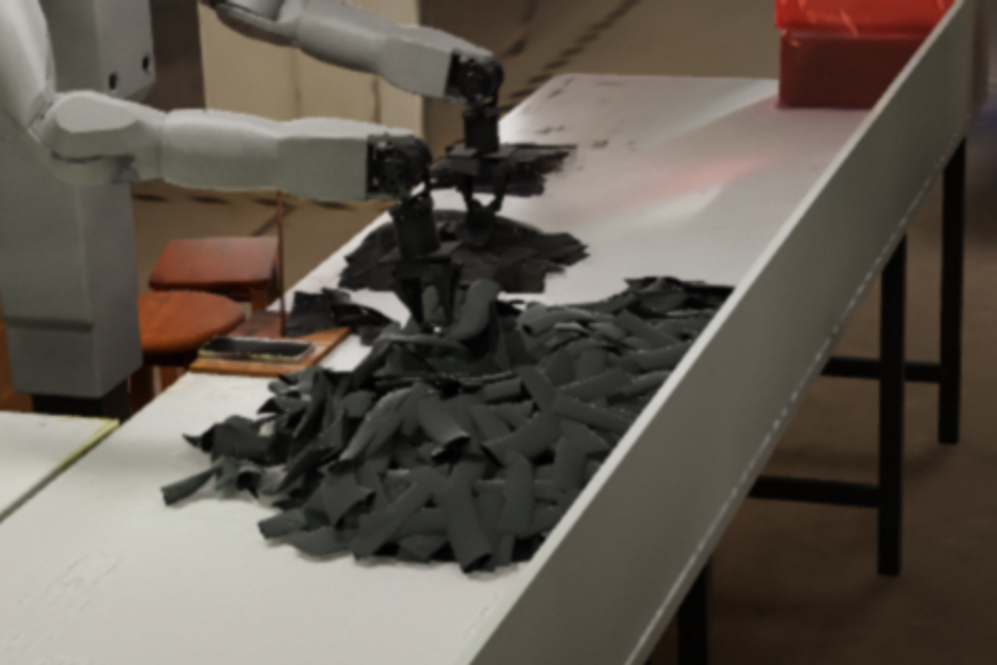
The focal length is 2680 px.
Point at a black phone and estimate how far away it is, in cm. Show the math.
Pixel: (238, 347)
Edges: (201, 346), (312, 354)
Apparent span = √((312 - 201)² + (354 - 346)²) = 111 px
Real span ≈ 17.1 cm
Distance from the camera = focal length × real span / apparent span = 2680 × 17.1 / 111 = 412.9 cm
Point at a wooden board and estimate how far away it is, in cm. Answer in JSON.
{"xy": [326, 345], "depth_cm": 403.3}
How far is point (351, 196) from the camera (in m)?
3.53
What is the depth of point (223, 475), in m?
3.52
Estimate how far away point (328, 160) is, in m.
3.51
